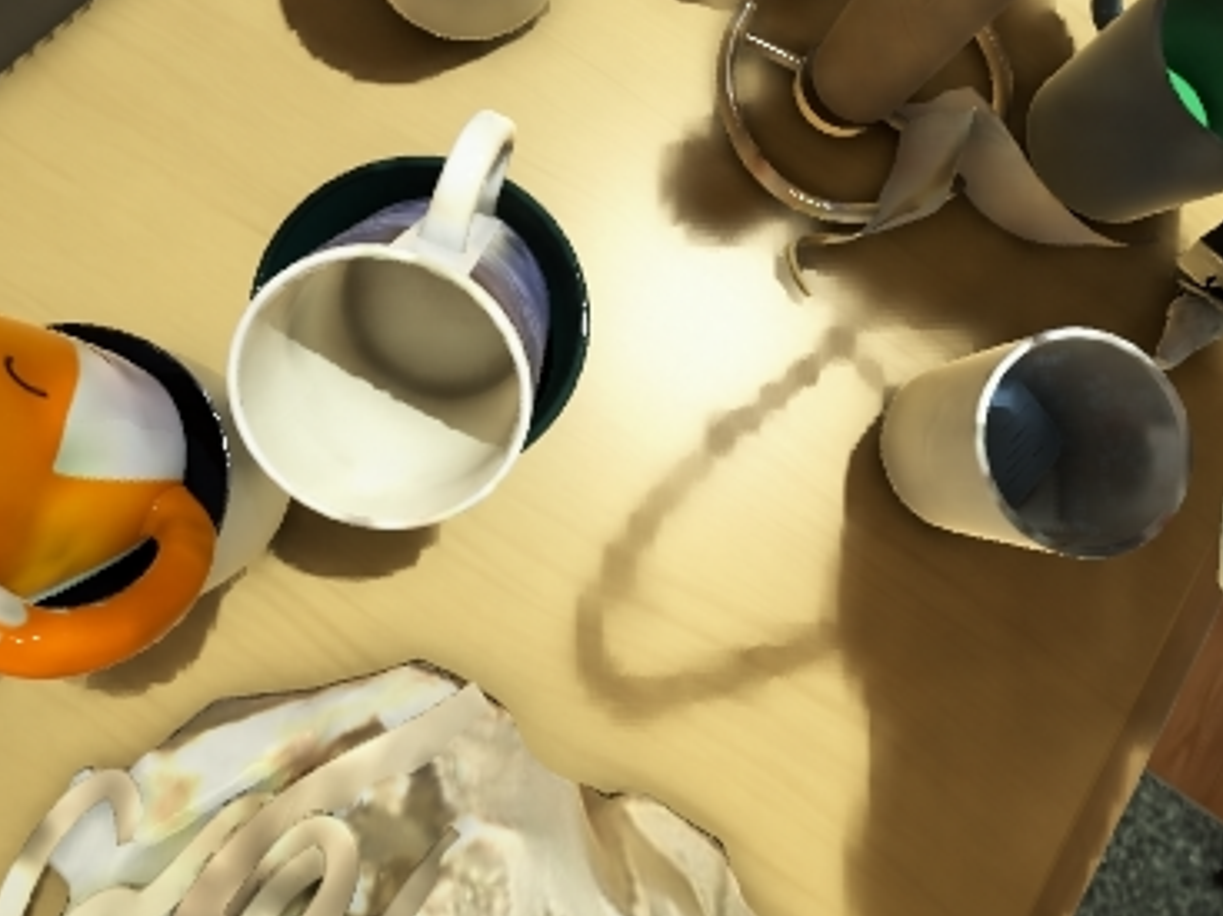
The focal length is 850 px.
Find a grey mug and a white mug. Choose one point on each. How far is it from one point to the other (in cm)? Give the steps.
Grey mug: pixel (1124, 114), depth ≈ 32.2 cm
White mug: pixel (451, 301), depth ≈ 29.5 cm
Difference across the image ≈ 26.1 cm
Depth difference = 32.2 - 29.5 = 2.7 cm
Total distance = sqrt(difference across the image^2 + depth difference^2) = sqrt(26.1^2 + 2.7^2) = 26.2 cm
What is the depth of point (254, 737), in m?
0.303
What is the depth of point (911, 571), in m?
0.356
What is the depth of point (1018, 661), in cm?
35.5
